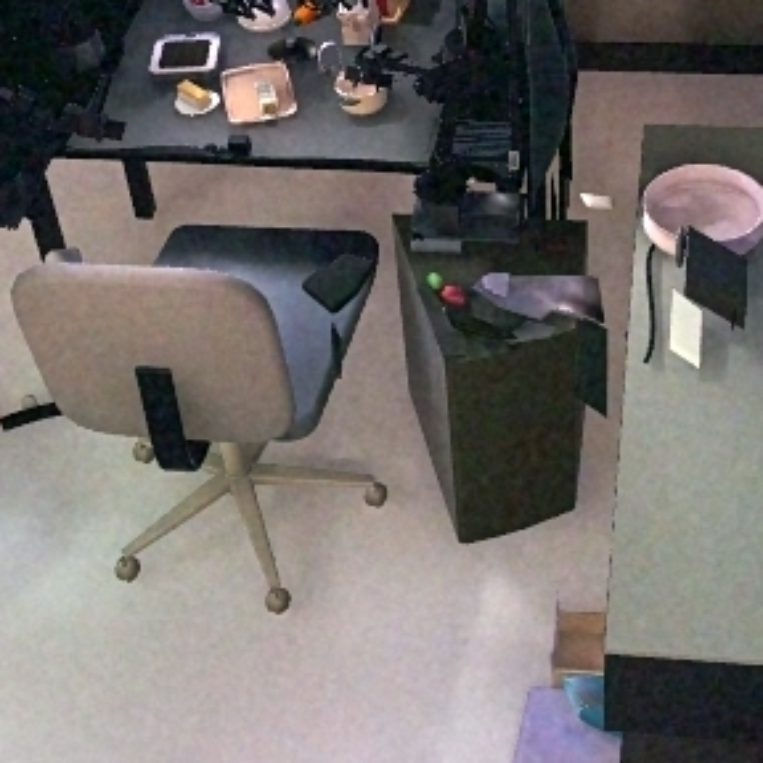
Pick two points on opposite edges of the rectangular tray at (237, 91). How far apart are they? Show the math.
Actual size ≈ 15.1 cm
Edges: (225, 99), (291, 86)
Size in pixels = √((291 − 225)² + (99 − 86)²) = 67 px
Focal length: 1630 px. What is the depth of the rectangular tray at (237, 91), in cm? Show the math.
Distance from the camera = focal length × actual size ÷ size in pixels = 1630 × 15.1 ÷ 67 = 367.4 cm
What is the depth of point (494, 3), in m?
3.911
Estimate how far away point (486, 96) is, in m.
3.590
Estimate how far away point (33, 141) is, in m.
3.614
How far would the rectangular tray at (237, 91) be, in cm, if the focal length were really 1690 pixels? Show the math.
Distance from the camera = focal length × actual size ÷ size in pixels = 1690 × 15.1 ÷ 67 = 380.9 cm
